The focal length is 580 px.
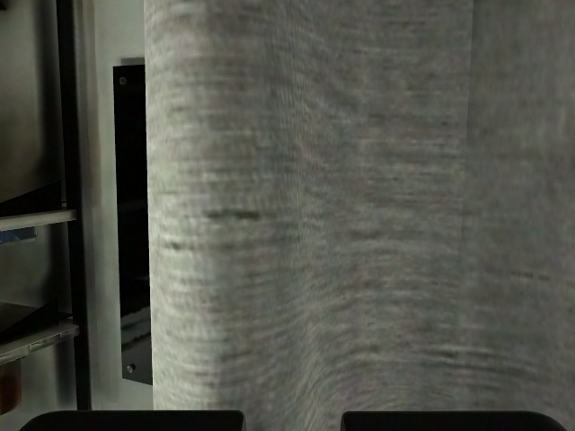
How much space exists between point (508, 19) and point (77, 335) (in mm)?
1648

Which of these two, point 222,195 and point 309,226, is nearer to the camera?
point 222,195

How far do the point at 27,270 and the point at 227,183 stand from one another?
1.894m

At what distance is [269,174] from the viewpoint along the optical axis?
0.507 ft

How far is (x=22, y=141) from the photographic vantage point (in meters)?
1.789

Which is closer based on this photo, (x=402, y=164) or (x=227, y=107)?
(x=227, y=107)

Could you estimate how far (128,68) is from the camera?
1539 mm

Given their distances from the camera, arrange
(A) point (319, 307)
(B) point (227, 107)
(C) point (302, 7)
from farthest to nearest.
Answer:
(A) point (319, 307)
(C) point (302, 7)
(B) point (227, 107)

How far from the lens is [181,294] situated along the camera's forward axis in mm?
151

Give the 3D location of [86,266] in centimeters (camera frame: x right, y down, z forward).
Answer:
(-56.3, 14.2, 162.6)

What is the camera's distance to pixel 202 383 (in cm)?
15.0

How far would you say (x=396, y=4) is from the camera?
199 millimetres

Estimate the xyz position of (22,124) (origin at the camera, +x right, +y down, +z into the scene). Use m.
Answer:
(-0.812, -0.280, 1.778)

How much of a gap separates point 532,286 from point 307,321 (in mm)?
80

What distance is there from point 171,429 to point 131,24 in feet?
5.410

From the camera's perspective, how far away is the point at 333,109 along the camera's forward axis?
19.1 centimetres

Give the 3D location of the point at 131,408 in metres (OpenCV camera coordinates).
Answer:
(-0.463, 0.573, 1.722)

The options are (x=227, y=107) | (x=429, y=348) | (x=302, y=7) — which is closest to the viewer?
(x=227, y=107)

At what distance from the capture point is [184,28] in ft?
0.471

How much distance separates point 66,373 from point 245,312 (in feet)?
6.138

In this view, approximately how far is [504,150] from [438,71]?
1.38 inches

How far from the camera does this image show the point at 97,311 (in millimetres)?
1736
